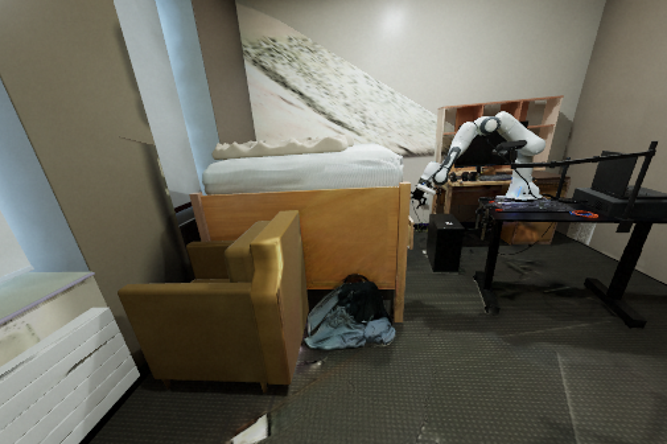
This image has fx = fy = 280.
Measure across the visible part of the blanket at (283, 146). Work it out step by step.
Real span ≈ 123.4 cm
Endpoints: (212, 151), (353, 142)
Apparent span = sqrt((353 - 212)^2 + (151 - 142)^2) = 141 px
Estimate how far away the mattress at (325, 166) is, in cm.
187.0
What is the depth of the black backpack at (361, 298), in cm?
201.2
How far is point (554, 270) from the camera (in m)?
2.66
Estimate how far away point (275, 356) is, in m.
1.41
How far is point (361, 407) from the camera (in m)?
1.45
